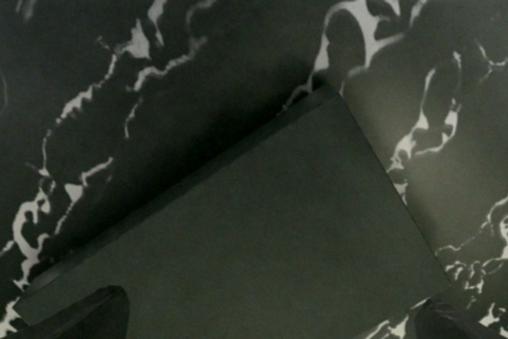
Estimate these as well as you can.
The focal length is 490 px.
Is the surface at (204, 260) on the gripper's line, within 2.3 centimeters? no
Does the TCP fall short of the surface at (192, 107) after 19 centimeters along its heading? no
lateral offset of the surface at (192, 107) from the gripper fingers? left 3.4 centimeters
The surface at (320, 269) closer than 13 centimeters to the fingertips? yes
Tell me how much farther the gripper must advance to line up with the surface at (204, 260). 4.0 centimeters
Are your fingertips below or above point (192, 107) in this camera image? below
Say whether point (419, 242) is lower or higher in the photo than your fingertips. higher
